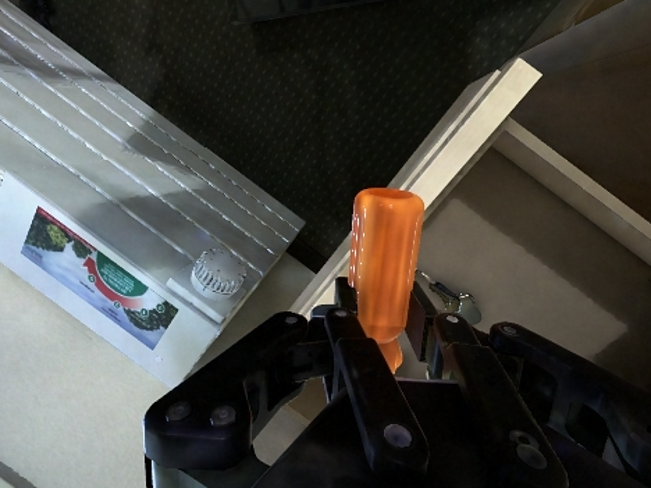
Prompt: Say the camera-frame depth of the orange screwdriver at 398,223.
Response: Maybe 13.2 cm.

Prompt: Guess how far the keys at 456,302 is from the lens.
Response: 37.2 cm from the camera.

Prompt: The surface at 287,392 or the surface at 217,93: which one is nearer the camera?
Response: Should be the surface at 287,392.

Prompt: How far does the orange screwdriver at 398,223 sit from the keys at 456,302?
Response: Around 27.7 cm, point to point.

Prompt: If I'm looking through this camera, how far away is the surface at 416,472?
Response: It's about 6.4 cm away.

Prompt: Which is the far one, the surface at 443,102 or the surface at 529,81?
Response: The farther one is the surface at 443,102.

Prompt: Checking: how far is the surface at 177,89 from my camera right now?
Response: Roughly 88.2 cm from the viewpoint.

